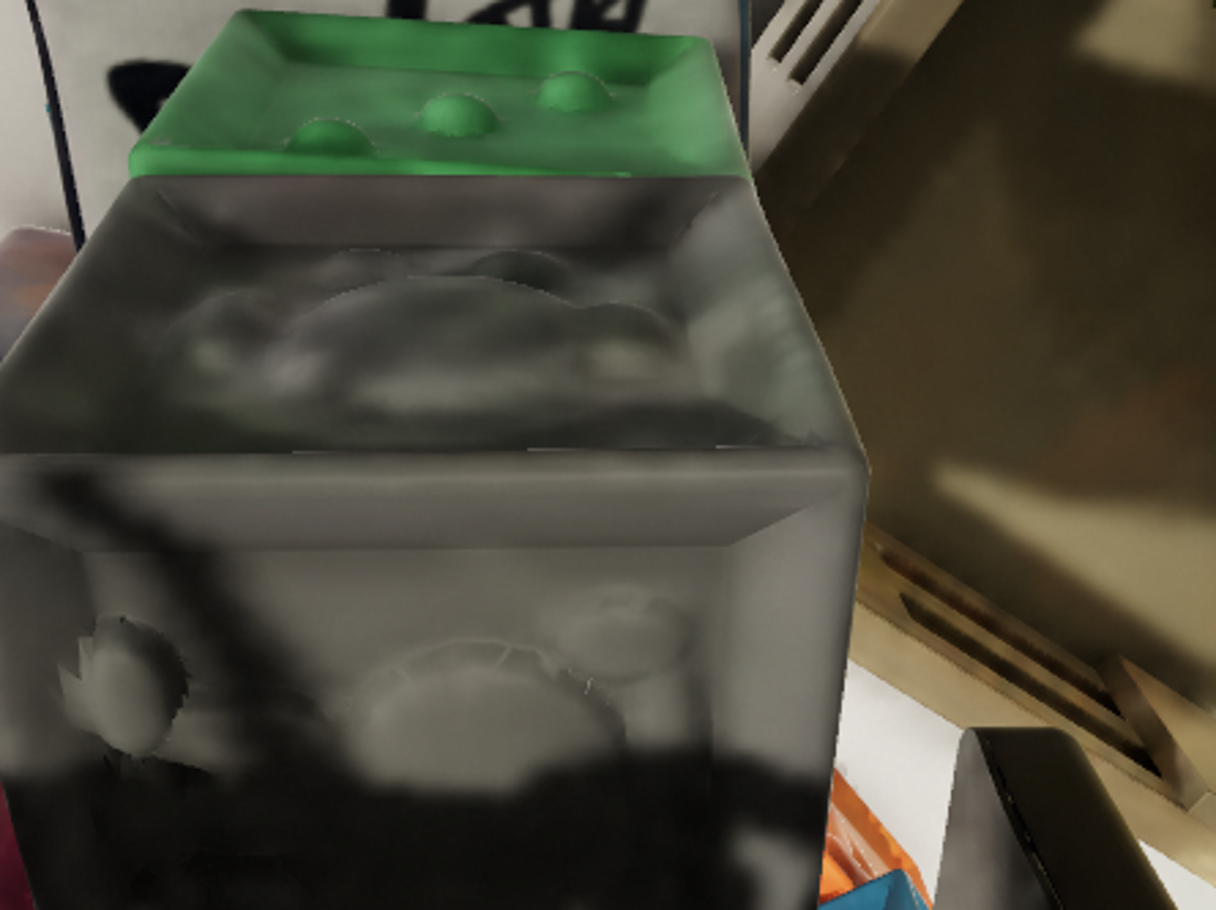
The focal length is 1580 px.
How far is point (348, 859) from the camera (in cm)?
10.8
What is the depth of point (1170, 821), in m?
0.26
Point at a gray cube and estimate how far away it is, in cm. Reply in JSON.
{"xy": [542, 684], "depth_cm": 10.1}
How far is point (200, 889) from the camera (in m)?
0.11
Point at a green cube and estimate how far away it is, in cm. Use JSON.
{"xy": [353, 118], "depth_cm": 15.7}
